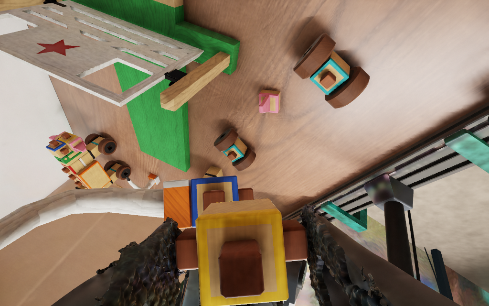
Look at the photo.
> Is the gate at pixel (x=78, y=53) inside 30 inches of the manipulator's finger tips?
yes
